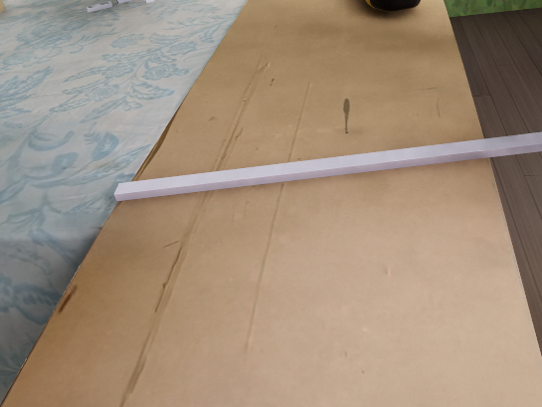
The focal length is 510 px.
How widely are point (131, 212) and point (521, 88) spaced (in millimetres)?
1888

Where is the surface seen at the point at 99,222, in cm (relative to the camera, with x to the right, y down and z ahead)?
(-9.0, 1.0, 27.0)

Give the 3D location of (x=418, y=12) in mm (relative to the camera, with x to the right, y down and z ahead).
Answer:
(125, -162, 424)

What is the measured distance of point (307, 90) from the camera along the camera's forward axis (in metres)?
0.342

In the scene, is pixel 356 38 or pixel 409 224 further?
pixel 356 38

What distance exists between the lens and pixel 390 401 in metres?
0.164

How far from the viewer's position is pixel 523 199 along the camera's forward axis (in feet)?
4.446

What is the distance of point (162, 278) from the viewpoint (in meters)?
0.224

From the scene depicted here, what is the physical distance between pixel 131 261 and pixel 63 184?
100 mm

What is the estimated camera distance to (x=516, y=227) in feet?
4.196

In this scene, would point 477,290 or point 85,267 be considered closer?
point 477,290

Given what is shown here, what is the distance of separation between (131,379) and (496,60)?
7.126 feet

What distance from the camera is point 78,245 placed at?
0.881 ft

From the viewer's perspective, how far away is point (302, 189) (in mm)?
255

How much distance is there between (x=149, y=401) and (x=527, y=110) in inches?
71.18

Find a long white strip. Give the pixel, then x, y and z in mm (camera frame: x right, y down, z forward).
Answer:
[420,152], at (76, -26, 254)

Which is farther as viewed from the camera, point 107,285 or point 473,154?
point 473,154

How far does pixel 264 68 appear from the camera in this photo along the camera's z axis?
384mm
